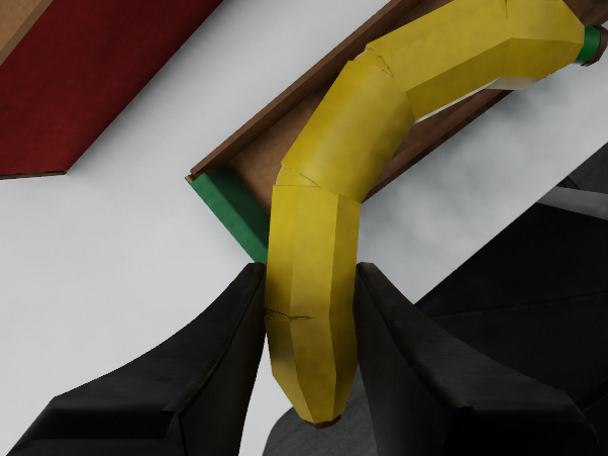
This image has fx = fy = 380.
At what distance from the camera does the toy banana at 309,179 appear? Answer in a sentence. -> In camera coordinates, the toy banana at 309,179 has a depth of 4.0 inches.
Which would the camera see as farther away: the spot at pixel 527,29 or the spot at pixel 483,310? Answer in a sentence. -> Checking the spot at pixel 527,29 against the spot at pixel 483,310, the farther from the camera turns out to be the spot at pixel 483,310.
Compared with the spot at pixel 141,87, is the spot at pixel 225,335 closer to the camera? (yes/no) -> yes
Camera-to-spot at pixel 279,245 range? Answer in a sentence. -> The estimated depth of the spot at pixel 279,245 from the camera is 4.2 inches.
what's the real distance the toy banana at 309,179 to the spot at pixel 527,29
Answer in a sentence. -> Measured in 3D, the distance from the toy banana at 309,179 to the spot at pixel 527,29 is 2.9 inches.
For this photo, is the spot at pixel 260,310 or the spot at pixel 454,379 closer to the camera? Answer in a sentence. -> Of the two, the spot at pixel 260,310 and the spot at pixel 454,379, the one nearest the camera is the spot at pixel 454,379.
